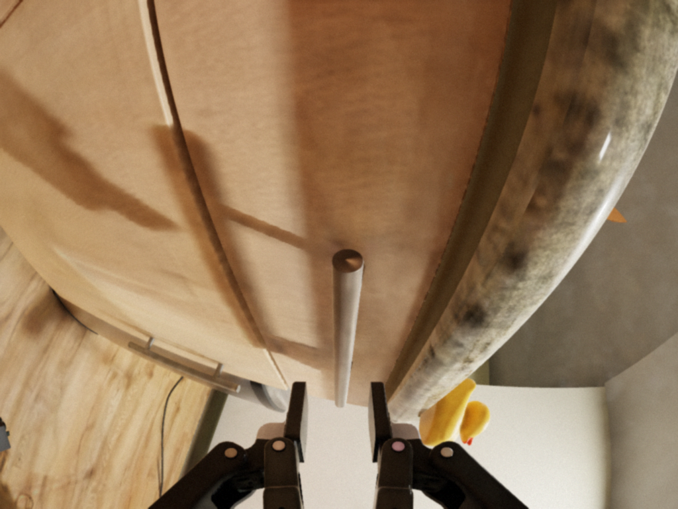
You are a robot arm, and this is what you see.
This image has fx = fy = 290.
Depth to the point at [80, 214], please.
0.168 m.
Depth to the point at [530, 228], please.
0.070 m.
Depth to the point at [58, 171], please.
0.136 m.
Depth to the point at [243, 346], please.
0.269 m.
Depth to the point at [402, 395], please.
0.209 m.
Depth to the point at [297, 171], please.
0.109 m.
